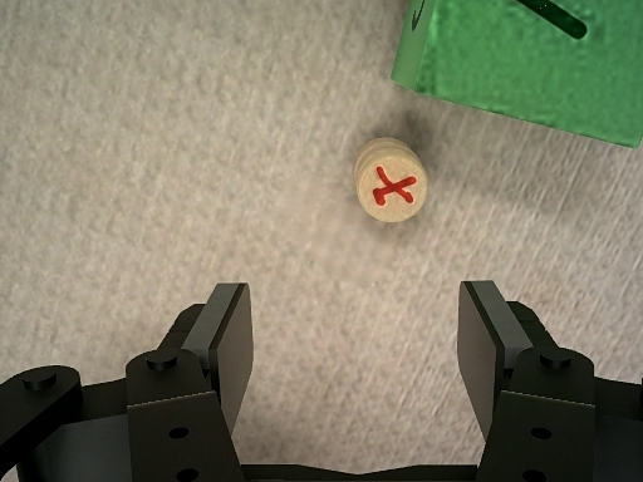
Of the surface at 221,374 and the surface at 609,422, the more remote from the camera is the surface at 221,374.
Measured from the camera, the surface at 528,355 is 4 inches away.
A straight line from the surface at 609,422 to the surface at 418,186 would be 5 inches long.
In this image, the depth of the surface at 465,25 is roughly 7 inches.
